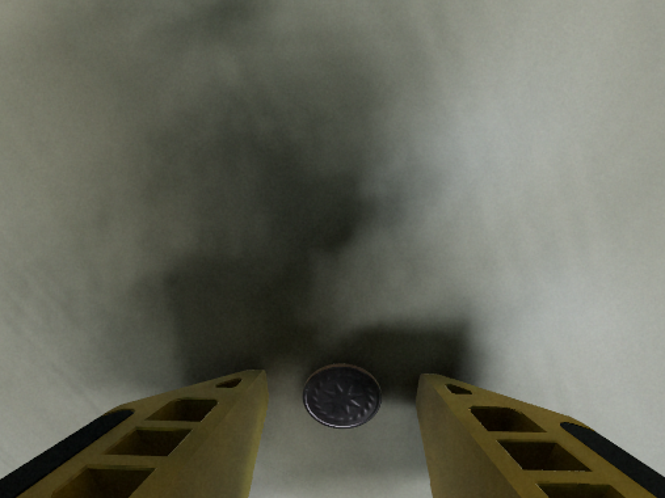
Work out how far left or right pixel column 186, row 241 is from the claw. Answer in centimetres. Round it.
Left by 4 centimeters
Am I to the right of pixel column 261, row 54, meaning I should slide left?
Yes
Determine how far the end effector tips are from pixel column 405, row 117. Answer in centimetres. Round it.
7 centimeters
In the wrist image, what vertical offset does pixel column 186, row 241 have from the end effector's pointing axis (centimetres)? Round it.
Up by 4 centimeters
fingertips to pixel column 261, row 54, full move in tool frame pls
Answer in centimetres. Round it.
Left by 2 centimeters, then up by 8 centimeters, then forward by 1 centimeter
